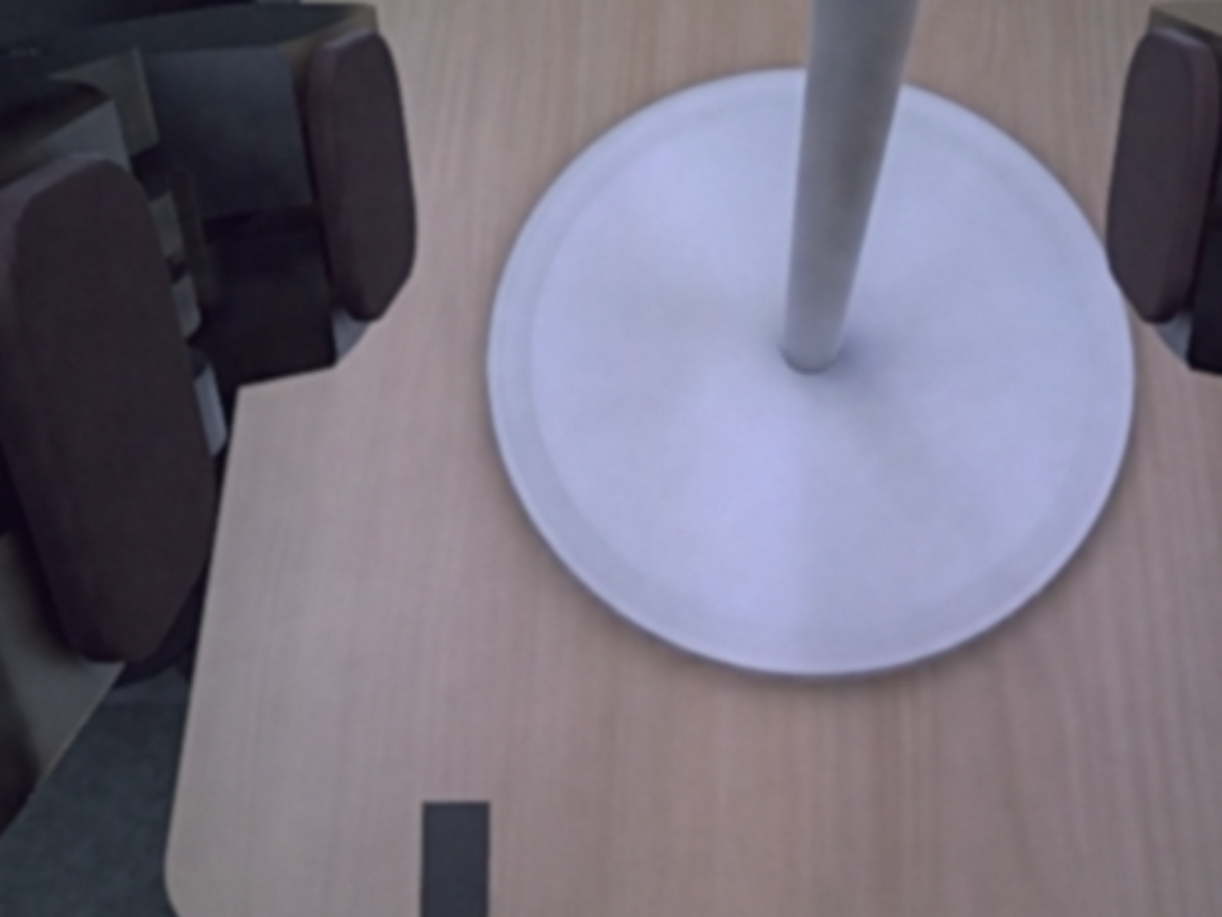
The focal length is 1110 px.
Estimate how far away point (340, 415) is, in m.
0.365
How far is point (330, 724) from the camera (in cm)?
33.7
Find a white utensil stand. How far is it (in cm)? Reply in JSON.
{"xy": [759, 390], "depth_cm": 35.6}
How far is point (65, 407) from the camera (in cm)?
6.2
